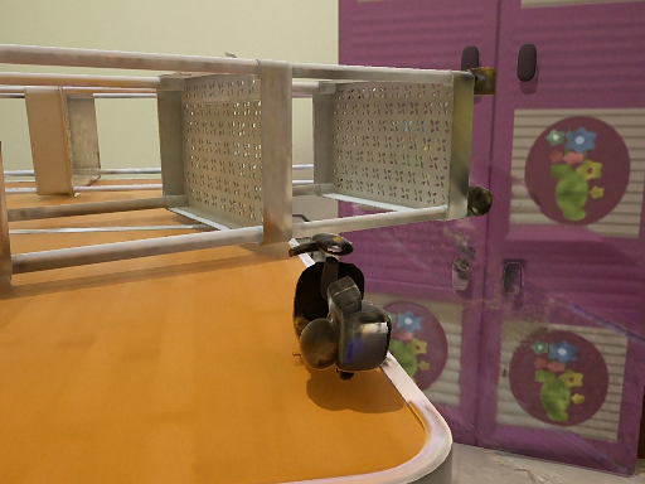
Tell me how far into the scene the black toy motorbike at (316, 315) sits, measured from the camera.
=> Depth: 34.6cm.
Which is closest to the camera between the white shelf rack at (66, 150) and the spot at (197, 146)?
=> The spot at (197, 146) is closer.
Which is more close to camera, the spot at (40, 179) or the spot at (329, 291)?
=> Should be the spot at (329, 291).
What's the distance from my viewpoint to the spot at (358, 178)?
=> It's about 93.8cm away.
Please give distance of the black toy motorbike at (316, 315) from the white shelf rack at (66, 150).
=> About 82.0cm, straight-line.
